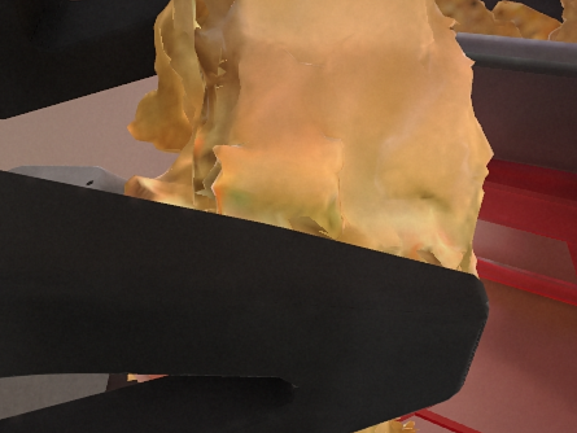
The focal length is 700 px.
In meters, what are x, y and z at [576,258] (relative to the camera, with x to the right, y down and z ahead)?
(0.313, 0.046, 0.744)

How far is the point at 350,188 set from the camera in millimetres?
64

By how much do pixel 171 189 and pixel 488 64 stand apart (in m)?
0.33

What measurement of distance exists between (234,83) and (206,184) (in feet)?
0.04

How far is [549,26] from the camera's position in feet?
1.97

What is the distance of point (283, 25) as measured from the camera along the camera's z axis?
2.56 inches

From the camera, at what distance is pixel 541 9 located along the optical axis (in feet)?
2.09

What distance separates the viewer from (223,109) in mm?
66

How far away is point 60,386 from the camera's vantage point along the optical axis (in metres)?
0.67

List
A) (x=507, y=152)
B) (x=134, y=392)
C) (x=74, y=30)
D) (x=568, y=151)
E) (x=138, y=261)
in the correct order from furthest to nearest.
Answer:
(x=507, y=152) → (x=568, y=151) → (x=74, y=30) → (x=134, y=392) → (x=138, y=261)

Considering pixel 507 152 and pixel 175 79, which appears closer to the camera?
pixel 175 79

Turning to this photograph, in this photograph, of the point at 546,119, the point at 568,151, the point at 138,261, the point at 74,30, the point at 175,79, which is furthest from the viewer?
the point at 568,151

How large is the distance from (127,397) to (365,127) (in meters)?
0.03

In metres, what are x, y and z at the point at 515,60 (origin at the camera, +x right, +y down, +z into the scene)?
(0.117, -0.080, 0.355)

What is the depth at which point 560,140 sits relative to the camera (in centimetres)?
49.4

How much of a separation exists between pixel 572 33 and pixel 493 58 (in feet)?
0.67

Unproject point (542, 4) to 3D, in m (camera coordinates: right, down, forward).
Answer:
(0.236, -0.197, 0.638)

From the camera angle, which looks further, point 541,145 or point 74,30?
point 541,145

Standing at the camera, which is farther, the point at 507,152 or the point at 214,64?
the point at 507,152

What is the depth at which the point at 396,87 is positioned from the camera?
0.208 feet

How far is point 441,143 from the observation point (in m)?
0.06

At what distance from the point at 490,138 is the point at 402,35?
508 mm

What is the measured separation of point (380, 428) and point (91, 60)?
7.5cm
